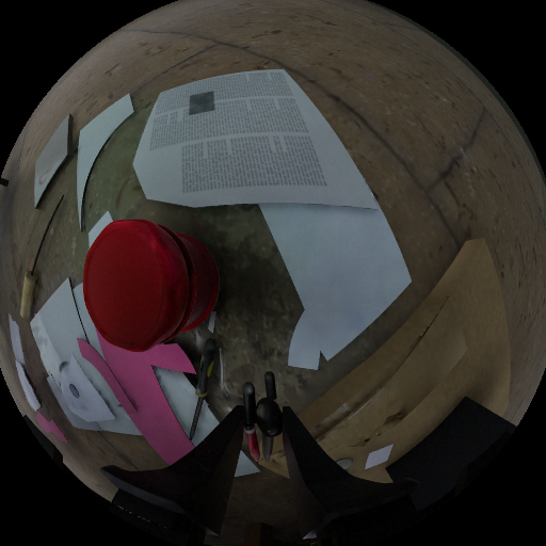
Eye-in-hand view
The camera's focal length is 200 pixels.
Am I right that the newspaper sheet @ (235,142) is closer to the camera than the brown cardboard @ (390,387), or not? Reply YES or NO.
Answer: NO
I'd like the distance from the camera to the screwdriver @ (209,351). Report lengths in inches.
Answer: 6.2 in
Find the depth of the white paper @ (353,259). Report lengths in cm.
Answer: 17.1 cm
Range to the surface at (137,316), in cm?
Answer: 9.2 cm
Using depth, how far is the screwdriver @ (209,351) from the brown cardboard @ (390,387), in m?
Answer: 0.161 m
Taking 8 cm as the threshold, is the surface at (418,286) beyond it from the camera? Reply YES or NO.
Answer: YES
